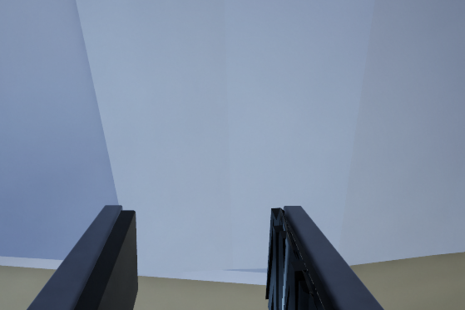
How far into the scene is the point at (316, 202), counting from the camera, in mm?
213
How far into the scene is the point at (451, 76), counting from the camera, in mm?
181
How far into the scene is the point at (352, 175), counting from the camera, in mm?
204
Where do I need to move, side to side and up and down, to be pointing at the point at (451, 76), in mm?
98 to the right, then 32 up
